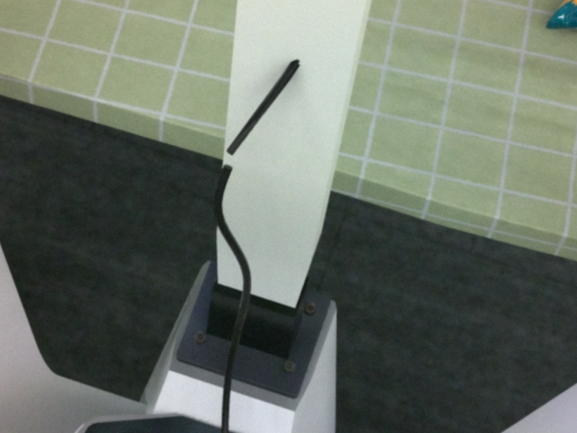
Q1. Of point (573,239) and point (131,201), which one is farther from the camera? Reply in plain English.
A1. Looking at point (131,201) and point (573,239), the one further back is point (131,201).

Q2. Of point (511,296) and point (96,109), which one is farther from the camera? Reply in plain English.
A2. Looking at point (96,109) and point (511,296), the one further back is point (511,296).

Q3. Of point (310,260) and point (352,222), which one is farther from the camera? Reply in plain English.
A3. Looking at point (352,222) and point (310,260), the one further back is point (352,222).

